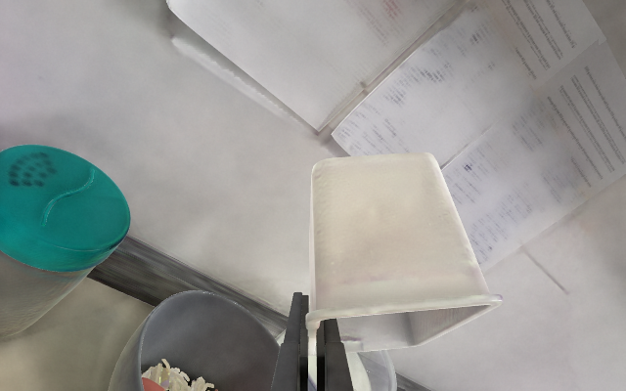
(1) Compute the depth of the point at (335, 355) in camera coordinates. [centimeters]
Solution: about 14.9cm
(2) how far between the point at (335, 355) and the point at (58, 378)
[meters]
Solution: about 0.253m
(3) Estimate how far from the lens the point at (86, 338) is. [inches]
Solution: about 13.1in
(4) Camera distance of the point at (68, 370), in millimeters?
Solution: about 308mm
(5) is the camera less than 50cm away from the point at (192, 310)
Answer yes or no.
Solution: yes
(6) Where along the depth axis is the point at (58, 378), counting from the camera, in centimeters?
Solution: about 29.9cm
